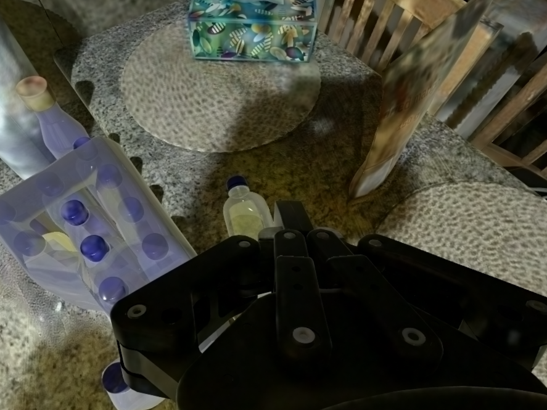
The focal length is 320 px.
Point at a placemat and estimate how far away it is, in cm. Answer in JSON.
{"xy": [164, 94], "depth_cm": 58.7}
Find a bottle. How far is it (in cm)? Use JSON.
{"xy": [30, 90], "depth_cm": 46.0}
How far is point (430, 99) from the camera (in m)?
0.412
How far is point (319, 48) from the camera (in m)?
0.647
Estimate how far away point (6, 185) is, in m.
0.650
